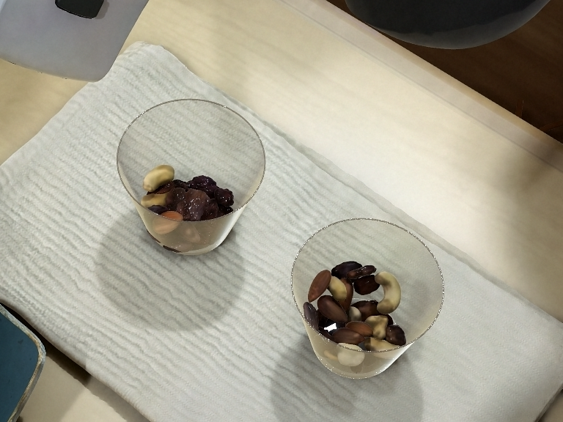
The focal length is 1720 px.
What's the z-distance of pixel [313, 206] from the camera?
Options: 74.1 centimetres | 109.9 centimetres | 162.8 centimetres
109.9 centimetres
How far into the scene is the almond near [322, 279], counting from the camera?
Options: 101.8 centimetres | 182.7 centimetres
101.8 centimetres
What's the distance to pixel [274, 67] from the camera position?
Options: 55.8 centimetres | 116.2 centimetres | 242.2 centimetres | 26.8 centimetres
116.2 centimetres
What's the camera's distance to the cranberry near [196, 203]?
Options: 106.4 centimetres | 499.5 centimetres | 230.5 centimetres
106.4 centimetres
What distance is the clear plastic cup near [218, 154] from the camera at?
Options: 41.3 centimetres | 66.7 centimetres | 107.6 centimetres | 25.6 centimetres
107.6 centimetres
